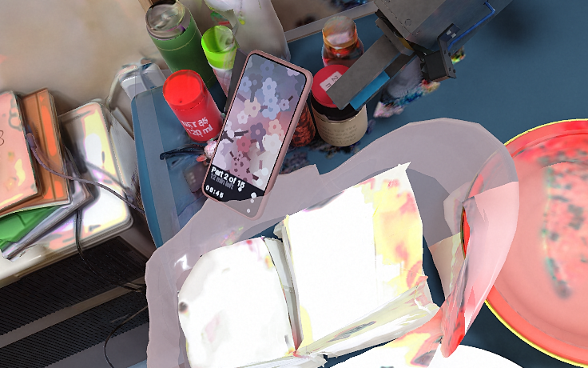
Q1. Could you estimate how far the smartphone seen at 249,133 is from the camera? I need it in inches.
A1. 26.2 in.

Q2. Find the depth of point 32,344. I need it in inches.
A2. 42.9 in.

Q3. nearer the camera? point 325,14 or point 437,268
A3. Point 437,268.

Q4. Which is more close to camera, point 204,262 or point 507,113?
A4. Point 204,262.

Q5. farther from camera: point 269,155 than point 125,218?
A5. No.

